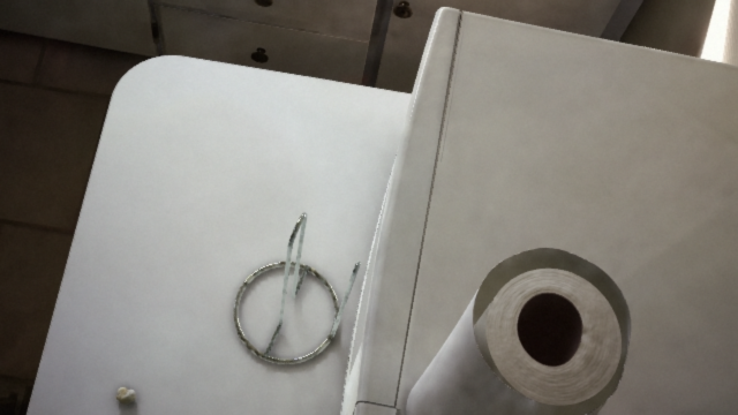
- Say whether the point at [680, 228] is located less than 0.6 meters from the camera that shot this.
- no
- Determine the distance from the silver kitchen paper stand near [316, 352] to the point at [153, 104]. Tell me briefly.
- Around 0.397 meters, point to point.
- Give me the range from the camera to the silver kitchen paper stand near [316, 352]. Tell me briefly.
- 1.183 meters from the camera.
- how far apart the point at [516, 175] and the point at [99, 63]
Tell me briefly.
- Roughly 1.437 meters.
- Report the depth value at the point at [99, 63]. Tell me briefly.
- I'd say 2.163 meters.
